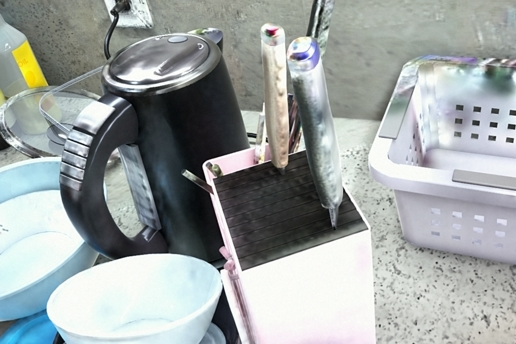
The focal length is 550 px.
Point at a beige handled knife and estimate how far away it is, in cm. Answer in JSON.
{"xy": [272, 58], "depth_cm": 33.6}
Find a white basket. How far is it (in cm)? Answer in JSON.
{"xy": [508, 225], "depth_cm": 55.1}
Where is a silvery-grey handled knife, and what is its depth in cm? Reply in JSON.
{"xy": [327, 167], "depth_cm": 31.7}
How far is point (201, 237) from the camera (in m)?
0.608
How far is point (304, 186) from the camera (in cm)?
39.0
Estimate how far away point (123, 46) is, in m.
0.888
